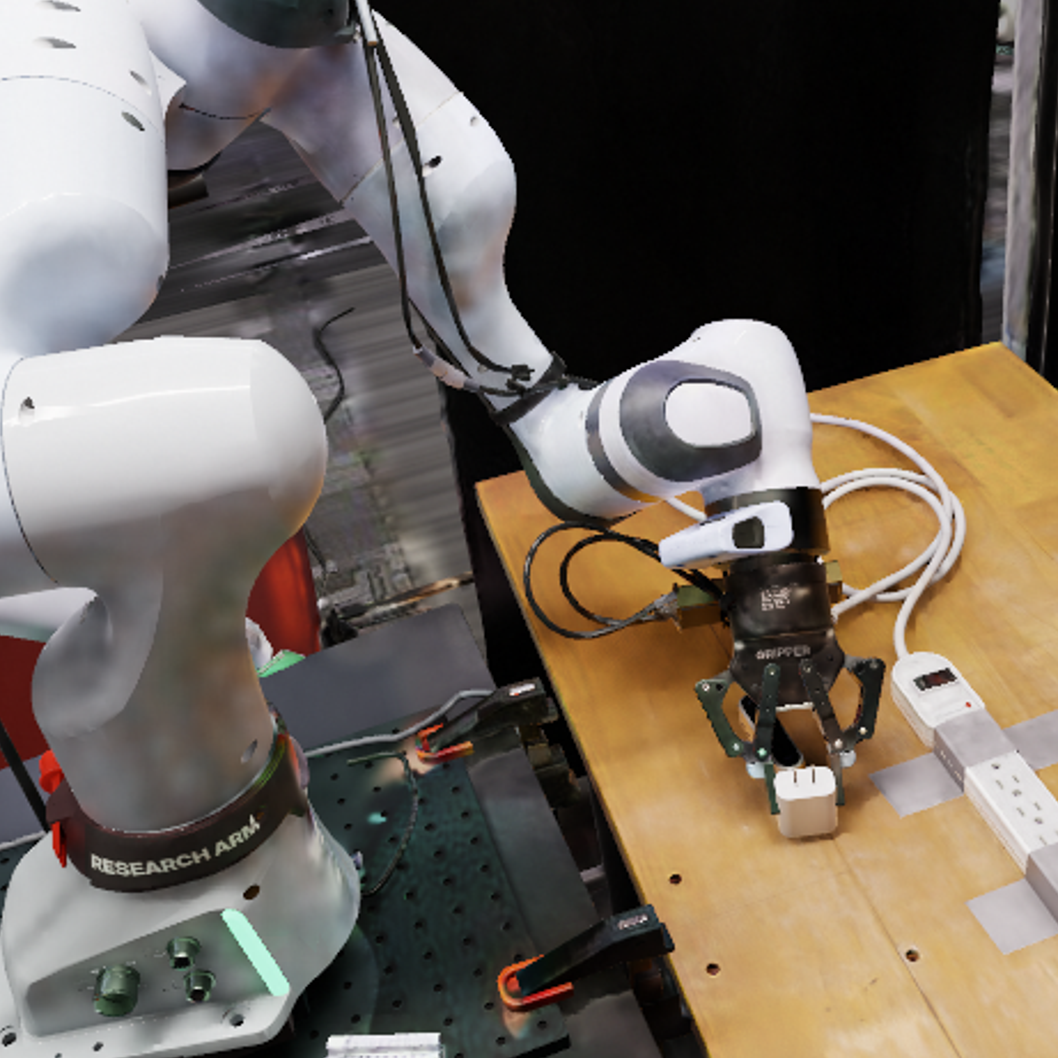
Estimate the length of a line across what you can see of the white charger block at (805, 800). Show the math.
Physical size ~ 4.8 cm
Edges: (803, 769), (809, 834)
Size in the image = sqrt((809 - 803)**2 + (834 - 769)**2) = 65 px
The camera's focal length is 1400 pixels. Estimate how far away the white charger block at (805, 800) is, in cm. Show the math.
Distance from the camera = focal length * physical size / size in the image = 1400 * 4.8 / 65 = 103.4 cm
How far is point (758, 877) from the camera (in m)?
0.993
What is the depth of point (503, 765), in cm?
100.7
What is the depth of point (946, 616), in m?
1.190
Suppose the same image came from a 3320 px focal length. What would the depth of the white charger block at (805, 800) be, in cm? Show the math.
Distance from the camera = focal length * physical size / size in the image = 3320 * 4.8 / 65 = 245.2 cm
